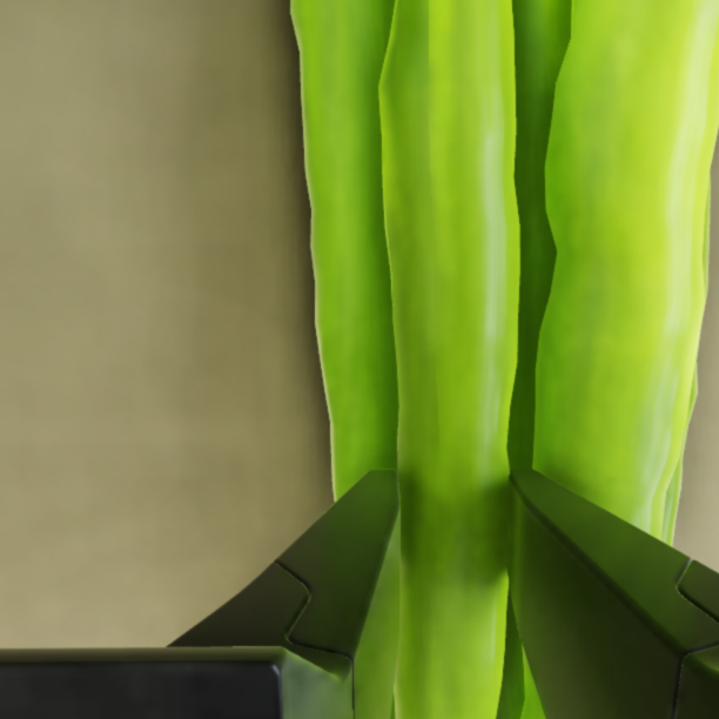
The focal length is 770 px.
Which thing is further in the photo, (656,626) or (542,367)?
(542,367)

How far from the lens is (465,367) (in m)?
0.096

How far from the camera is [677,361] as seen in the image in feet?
0.321

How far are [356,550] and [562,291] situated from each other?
1.82 inches

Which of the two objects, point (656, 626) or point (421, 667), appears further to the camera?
point (421, 667)

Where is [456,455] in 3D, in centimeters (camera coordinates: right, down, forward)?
(1.3, 1.2, 10.0)

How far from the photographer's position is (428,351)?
0.318 ft

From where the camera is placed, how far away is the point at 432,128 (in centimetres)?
9.1

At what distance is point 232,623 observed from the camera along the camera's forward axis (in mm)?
63

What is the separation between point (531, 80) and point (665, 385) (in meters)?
0.044

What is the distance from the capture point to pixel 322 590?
0.069m

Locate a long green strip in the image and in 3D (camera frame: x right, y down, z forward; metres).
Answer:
(624, 103), at (0.032, -0.031, 0.090)

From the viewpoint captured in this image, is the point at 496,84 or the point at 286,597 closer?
the point at 286,597

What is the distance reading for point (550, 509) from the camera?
8.9cm

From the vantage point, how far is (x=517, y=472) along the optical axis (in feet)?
0.341

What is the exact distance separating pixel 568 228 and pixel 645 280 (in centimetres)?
1.2

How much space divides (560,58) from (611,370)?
4.2cm

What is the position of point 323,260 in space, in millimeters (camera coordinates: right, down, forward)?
(-5, -14, 110)
